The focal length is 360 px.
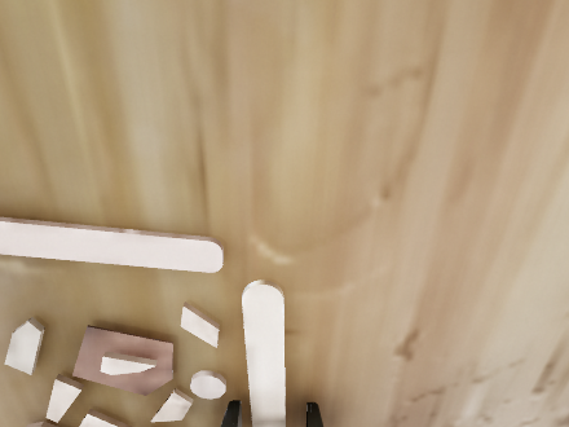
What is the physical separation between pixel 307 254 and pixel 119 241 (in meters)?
0.040

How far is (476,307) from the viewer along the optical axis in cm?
9.0

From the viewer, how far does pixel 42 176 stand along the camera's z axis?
7.3cm

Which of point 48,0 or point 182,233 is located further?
point 182,233

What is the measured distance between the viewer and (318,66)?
64 millimetres

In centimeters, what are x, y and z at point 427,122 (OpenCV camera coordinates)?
(2.7, -1.7, 6.9)

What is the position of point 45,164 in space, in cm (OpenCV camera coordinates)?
(-4.7, -1.0, 7.2)

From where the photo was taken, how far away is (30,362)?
0.094 meters

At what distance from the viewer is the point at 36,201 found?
7.6 cm

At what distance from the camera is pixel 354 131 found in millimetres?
69

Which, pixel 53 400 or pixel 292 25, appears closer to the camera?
pixel 292 25

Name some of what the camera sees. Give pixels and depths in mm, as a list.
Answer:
- short wooden stick (100, 238): 77 mm
- popsicle stick (270, 362): 95 mm
- wood chip (208, 328): 89 mm
- pinkish-brown flat polygon (98, 335): 90 mm

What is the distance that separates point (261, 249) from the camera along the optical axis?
0.081m

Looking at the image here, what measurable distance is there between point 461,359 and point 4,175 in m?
0.117

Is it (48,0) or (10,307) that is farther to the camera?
(10,307)

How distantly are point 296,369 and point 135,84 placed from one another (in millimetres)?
80

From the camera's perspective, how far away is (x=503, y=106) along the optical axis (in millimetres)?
67
